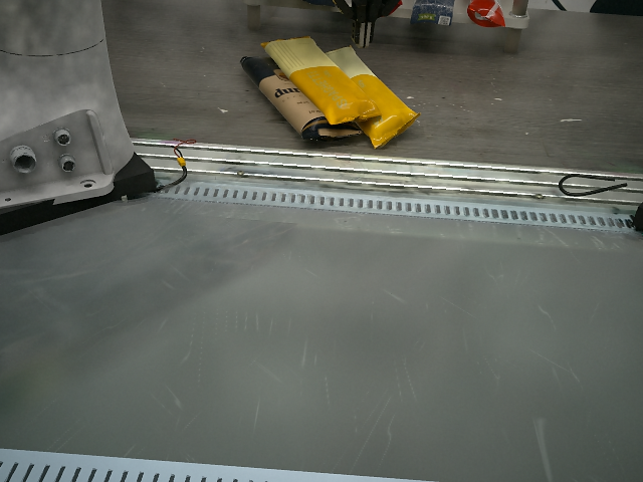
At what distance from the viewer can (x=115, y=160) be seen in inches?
29.89

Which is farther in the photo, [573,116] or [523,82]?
[523,82]

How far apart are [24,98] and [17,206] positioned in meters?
0.106

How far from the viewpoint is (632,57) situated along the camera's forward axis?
1.236 m

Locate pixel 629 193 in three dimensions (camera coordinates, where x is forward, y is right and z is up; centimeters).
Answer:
(83.6, 37.2, 5.8)

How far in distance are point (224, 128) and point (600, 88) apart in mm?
608

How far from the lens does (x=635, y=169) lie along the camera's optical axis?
0.893 m

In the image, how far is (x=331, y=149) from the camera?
90.1 centimetres

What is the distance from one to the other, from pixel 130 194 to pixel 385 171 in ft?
0.991

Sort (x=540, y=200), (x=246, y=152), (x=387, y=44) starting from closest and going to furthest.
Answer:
(x=540, y=200) → (x=246, y=152) → (x=387, y=44)

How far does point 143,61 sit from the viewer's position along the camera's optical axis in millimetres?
1109

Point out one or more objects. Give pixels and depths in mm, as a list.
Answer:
- yellow pasta bag (303, 58): 1027 mm
- black beige pasta bag (275, 87): 977 mm

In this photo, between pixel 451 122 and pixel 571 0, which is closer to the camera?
pixel 451 122

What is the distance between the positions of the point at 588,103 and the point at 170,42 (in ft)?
2.245

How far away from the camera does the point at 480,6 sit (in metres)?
1.110

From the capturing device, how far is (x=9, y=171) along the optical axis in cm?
70.6

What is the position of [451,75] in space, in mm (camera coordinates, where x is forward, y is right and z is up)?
(1125, 210, 267)

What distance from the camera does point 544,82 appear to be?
1119 mm
